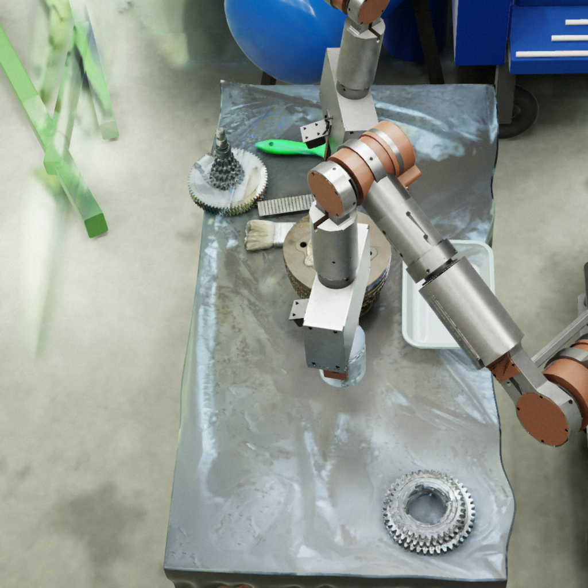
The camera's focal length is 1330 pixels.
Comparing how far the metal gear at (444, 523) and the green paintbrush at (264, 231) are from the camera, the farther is the green paintbrush.
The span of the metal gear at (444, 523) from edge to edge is 8 cm.
